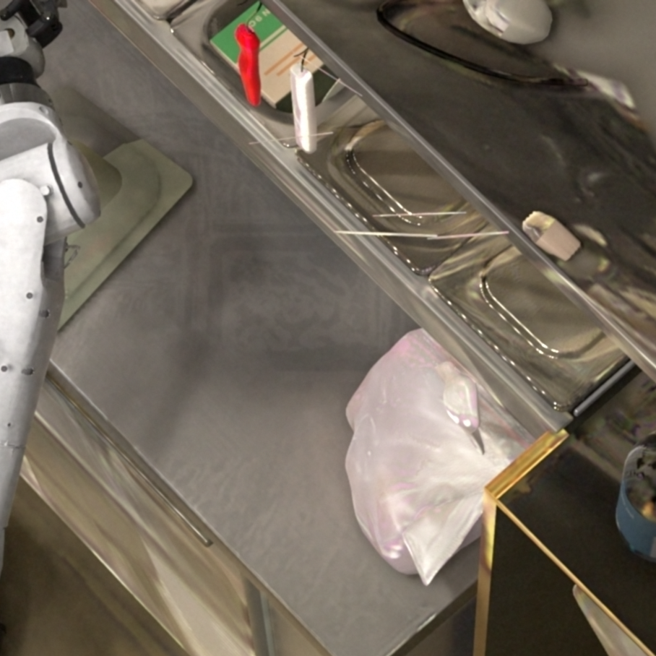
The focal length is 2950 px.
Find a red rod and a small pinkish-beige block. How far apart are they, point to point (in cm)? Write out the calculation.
Red rod: pixel (249, 50), depth ≈ 239.1 cm
Small pinkish-beige block: pixel (548, 232), depth ≈ 221.9 cm
Gap in the image plane ≈ 27.8 cm
Depth gap = 239.1 − 221.9 = 17.2 cm
Total distance = √(gap in the image plane² + depth gap²) = √(27.8² + 17.2²) = 32.7 cm
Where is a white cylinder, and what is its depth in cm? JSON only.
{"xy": [300, 90], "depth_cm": 236.0}
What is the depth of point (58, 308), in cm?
239.6
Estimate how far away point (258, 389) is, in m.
2.751
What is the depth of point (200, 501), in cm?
270.9
